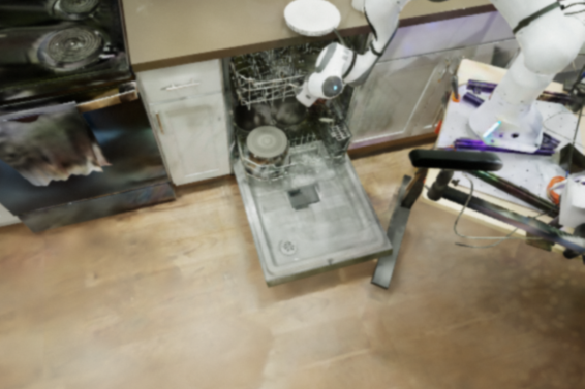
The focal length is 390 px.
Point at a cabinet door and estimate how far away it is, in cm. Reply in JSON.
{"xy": [199, 143], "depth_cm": 183.3}
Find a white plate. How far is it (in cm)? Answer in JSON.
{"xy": [310, 10], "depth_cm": 145.6}
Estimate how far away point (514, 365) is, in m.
1.73
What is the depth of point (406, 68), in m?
1.73
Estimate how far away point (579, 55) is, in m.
1.90
